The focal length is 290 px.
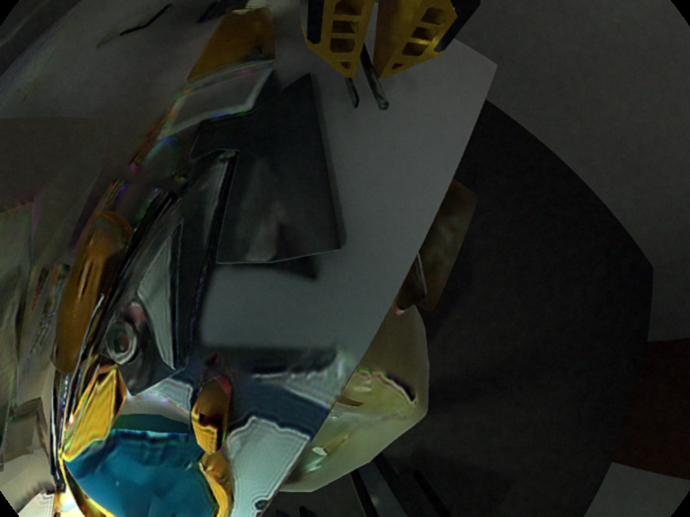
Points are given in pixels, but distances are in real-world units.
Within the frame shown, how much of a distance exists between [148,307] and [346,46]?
0.157 meters

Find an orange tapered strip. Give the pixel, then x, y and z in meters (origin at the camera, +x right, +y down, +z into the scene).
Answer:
(246, 38), at (-0.068, -0.151, 0.148)

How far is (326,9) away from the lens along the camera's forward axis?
80mm

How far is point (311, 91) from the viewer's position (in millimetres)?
156

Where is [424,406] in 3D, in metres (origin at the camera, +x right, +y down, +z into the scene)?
(0.091, 0.169, 0.290)

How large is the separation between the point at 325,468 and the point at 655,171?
1.877 m

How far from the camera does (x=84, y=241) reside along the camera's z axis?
0.089 m

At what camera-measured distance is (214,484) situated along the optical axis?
0.320 feet

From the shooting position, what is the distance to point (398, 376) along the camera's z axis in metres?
0.258

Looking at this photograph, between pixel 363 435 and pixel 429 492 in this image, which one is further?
pixel 429 492

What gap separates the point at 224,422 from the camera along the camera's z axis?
0.357ft

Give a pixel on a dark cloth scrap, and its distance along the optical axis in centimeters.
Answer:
(295, 224), 13.1 centimeters

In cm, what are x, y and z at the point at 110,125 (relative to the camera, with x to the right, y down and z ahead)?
(-11.2, -6.4, 9.4)

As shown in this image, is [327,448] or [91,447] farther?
[327,448]

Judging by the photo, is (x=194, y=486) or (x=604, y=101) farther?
(x=604, y=101)

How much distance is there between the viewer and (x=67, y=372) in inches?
3.35

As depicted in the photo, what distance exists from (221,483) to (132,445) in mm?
46

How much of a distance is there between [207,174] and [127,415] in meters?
0.136

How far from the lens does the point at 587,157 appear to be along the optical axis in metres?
1.095
